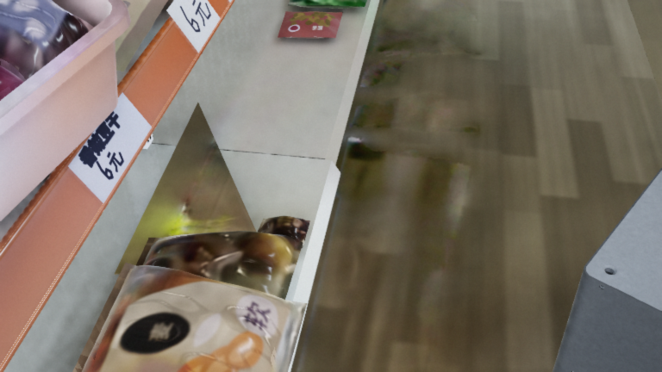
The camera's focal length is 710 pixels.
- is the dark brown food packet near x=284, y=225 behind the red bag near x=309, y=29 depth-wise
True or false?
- false
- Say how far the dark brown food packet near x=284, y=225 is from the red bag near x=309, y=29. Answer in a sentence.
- My estimate is 0.68 m.
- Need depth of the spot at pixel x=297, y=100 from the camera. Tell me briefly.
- About 1.44 m from the camera.
